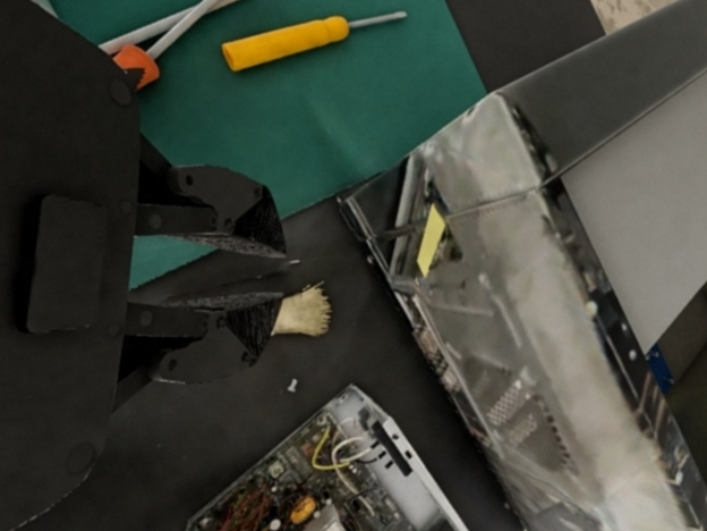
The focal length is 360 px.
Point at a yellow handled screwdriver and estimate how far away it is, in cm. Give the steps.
Location: (318, 30)
Edge pixels: (225, 58), (401, 12)
Span in pixels = √((401 − 225)² + (58 − 12)²) = 182 px
Actual span ≈ 16.2 cm
Distance = focal length × actual span ÷ span in pixels = 360 × 16.2 ÷ 182 = 32.0 cm
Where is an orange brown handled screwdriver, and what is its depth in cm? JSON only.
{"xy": [176, 18], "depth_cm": 25.7}
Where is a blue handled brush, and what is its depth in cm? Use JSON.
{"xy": [309, 320], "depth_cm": 28.3}
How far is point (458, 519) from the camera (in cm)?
23.9
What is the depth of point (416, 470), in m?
0.230
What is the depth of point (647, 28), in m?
0.156
